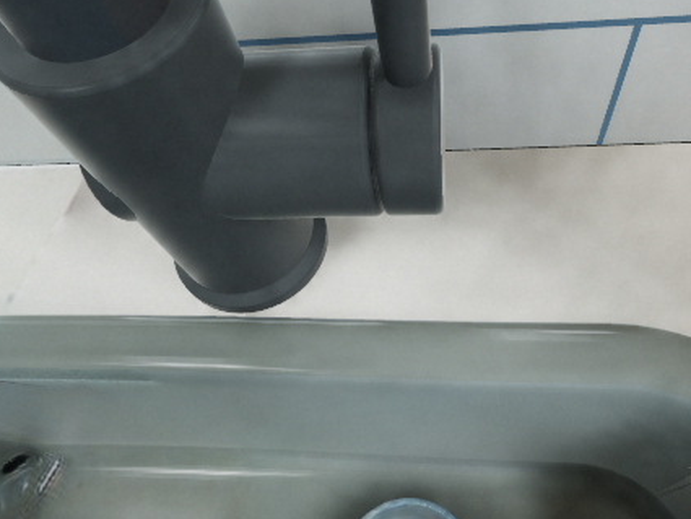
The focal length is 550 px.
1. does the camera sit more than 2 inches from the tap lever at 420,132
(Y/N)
Y.
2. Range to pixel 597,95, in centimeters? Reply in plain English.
Measured from the camera, pixel 597,95 is 11.9 centimeters away.
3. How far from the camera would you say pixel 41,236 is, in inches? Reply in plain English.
The estimated depth of pixel 41,236 from the camera is 6.0 inches.
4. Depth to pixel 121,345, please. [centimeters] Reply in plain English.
The range from the camera to pixel 121,345 is 12.5 centimeters.
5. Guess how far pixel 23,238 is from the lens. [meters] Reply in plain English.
From the lens, pixel 23,238 is about 0.152 meters away.
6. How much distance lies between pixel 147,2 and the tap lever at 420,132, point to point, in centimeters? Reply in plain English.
The vector from pixel 147,2 to the tap lever at 420,132 has a length of 4.0 centimeters.
